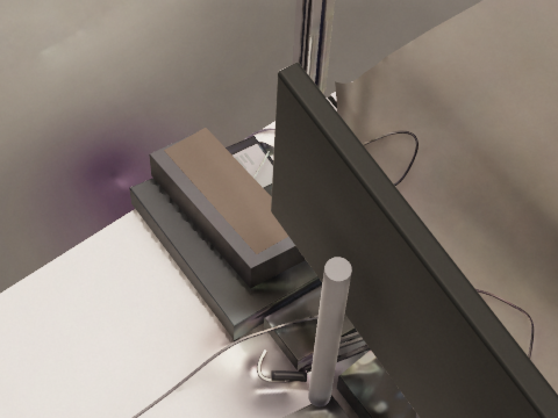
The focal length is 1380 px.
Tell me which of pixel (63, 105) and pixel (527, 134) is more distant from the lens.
I think pixel (63, 105).
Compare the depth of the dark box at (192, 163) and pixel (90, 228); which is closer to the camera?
Should be the dark box at (192, 163).
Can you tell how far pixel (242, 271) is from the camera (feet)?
It's roughly 6.5 feet from the lens.
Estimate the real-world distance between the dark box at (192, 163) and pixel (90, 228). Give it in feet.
About 3.1 feet.
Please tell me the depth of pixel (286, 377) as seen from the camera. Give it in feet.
6.5 feet or so.
